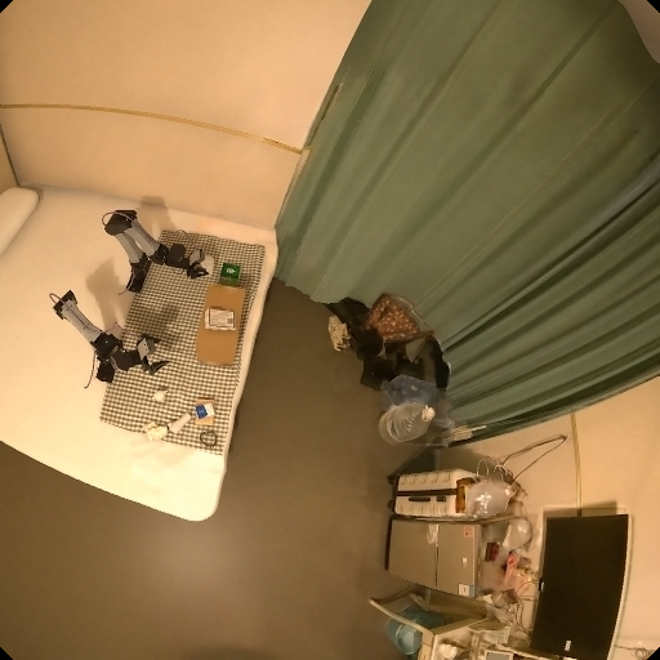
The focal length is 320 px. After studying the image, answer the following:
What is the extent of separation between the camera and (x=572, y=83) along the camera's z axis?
0.755 meters

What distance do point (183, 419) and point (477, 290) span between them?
2008 millimetres

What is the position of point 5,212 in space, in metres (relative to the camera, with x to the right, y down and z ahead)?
(-1.945, -0.708, 1.068)

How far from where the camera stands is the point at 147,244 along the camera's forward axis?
113.5 cm

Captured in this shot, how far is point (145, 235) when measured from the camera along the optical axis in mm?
1111

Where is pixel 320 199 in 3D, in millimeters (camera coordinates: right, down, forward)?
(-54, -733, 1663)

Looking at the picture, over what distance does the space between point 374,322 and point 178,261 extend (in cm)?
154.7

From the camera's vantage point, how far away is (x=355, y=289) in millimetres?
2268

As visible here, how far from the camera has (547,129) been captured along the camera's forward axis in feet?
3.356

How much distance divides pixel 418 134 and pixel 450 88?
269 mm

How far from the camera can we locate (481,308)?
2.221 metres

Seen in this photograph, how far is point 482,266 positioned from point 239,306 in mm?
1537

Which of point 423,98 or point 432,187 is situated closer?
point 423,98

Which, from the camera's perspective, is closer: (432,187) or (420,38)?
(420,38)

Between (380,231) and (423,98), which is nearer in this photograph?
(423,98)

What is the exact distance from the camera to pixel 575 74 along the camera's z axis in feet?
2.327

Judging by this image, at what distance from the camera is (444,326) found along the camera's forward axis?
2543mm
